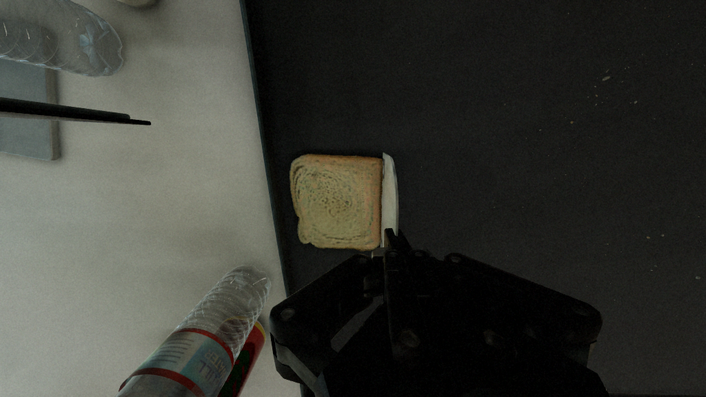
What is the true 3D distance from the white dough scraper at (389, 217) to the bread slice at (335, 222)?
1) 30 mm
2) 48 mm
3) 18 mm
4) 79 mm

4

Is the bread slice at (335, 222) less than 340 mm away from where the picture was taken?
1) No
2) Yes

2

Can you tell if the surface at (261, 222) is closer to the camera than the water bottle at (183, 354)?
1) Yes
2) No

2

